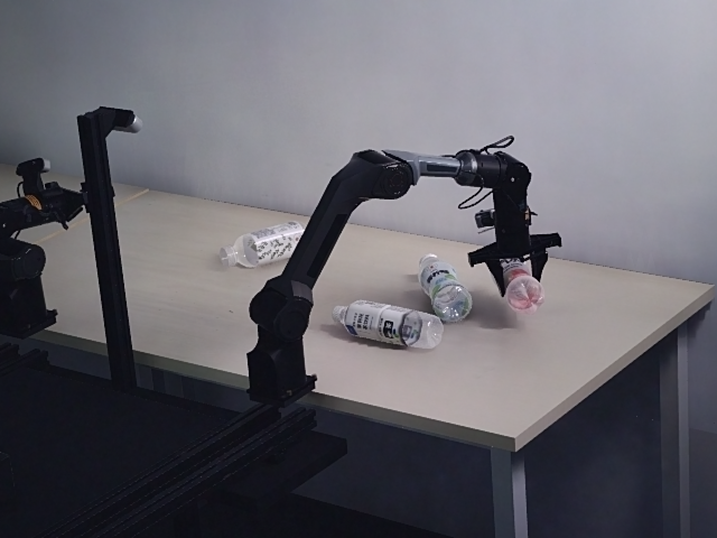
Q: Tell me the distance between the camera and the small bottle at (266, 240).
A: 12.1 ft
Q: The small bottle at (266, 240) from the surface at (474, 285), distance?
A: 1.4 ft
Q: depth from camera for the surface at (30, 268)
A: 11.1 ft
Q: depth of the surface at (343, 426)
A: 13.5 ft
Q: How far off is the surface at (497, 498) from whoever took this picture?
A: 10.0 ft
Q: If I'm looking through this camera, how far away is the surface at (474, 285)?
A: 11.6 ft
